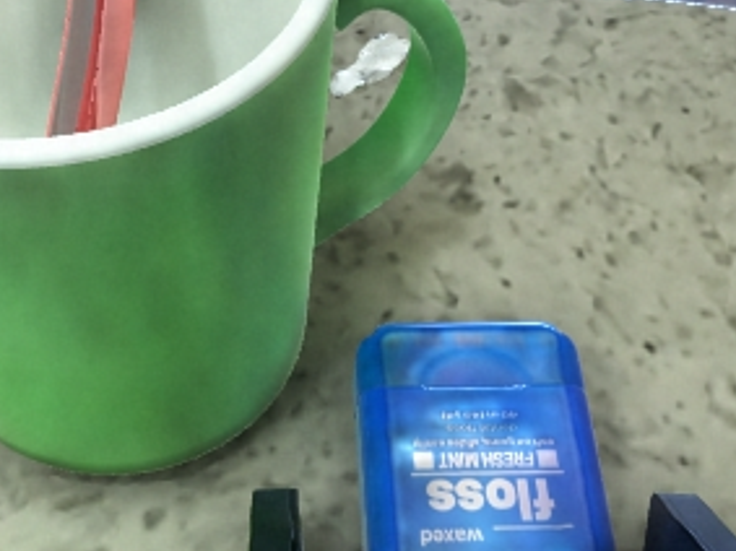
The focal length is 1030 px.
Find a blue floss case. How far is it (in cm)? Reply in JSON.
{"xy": [459, 534], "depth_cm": 16.6}
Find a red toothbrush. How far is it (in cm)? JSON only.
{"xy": [89, 66], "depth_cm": 15.5}
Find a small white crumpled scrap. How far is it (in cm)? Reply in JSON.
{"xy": [388, 58], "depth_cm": 24.2}
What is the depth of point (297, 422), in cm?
19.6
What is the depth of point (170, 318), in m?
0.145
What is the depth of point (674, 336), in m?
0.207
